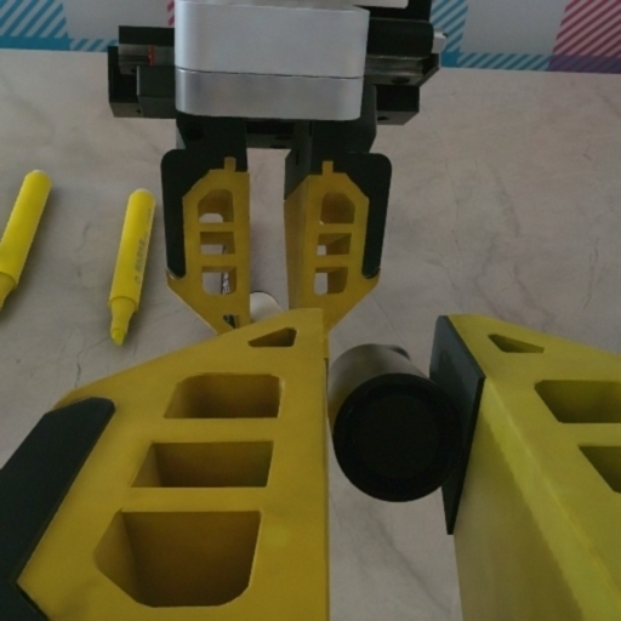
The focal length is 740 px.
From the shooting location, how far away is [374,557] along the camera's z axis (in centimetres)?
29.9

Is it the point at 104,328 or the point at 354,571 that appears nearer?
the point at 354,571

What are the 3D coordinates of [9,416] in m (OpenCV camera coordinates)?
(-0.137, 0.048, 0.339)

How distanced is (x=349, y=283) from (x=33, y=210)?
26.1 cm

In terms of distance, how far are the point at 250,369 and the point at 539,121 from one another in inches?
21.21

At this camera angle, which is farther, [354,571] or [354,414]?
[354,571]

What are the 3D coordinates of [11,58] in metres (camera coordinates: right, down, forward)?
(-0.237, -0.199, 0.588)

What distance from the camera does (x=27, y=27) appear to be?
646 millimetres

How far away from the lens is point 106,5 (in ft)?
2.085

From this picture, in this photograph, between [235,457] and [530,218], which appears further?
[530,218]

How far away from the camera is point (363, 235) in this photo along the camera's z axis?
234mm

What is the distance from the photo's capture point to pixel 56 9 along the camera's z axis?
63.6 cm

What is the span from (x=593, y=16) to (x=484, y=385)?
0.687 meters

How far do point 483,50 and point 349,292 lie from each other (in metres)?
0.519

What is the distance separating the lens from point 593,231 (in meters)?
0.466

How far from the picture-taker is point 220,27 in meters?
0.152

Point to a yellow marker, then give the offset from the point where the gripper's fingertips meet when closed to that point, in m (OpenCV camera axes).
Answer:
(36, 194), offset (-0.171, -0.073, 0.338)

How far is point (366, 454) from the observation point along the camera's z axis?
8.4 centimetres
